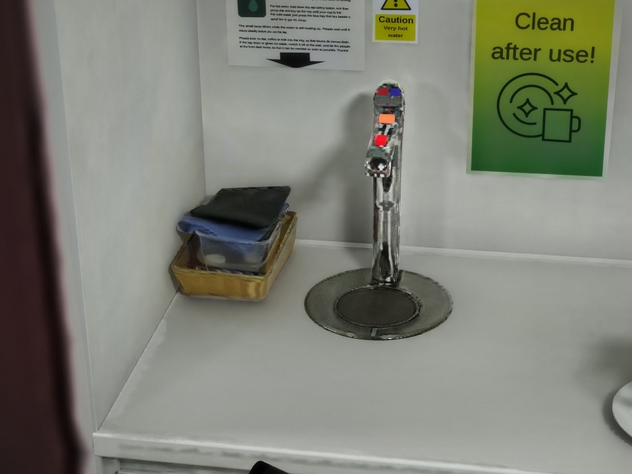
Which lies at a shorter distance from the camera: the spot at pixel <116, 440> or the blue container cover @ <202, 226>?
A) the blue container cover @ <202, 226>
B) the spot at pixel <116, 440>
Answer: B
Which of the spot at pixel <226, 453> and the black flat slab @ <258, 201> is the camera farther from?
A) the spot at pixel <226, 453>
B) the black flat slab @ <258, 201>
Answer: B
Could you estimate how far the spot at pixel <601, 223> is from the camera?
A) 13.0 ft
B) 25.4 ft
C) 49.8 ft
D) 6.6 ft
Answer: D
